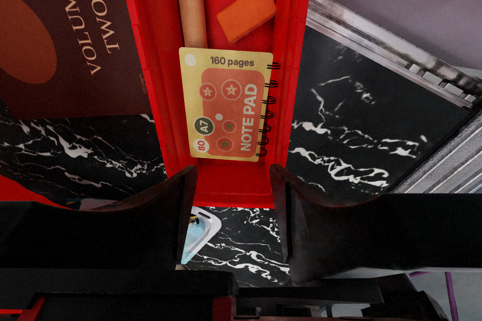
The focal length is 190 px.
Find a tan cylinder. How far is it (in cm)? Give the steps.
Position in the image: (193, 40)
Endpoints: (181, 19), (205, 17)
Size in the image = sqrt((205 - 181)^2 + (19 - 17)^2) = 24 px
Physical size: about 2.0 cm
Depth = focal length * physical size / size in the image = 190 * 2.0 / 24 = 15.8 cm
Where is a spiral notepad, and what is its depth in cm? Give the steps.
Position in the image: (214, 98)
Endpoints: (223, 159), (230, 49)
Size in the image = sqrt((230 - 223)^2 + (159 - 49)^2) = 110 px
Physical size: about 10.5 cm
Depth = focal length * physical size / size in the image = 190 * 10.5 / 110 = 18.1 cm
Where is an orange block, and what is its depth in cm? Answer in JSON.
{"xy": [255, 16], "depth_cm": 14.7}
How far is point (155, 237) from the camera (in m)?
0.089
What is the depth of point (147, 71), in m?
0.138
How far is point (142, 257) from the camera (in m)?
0.078
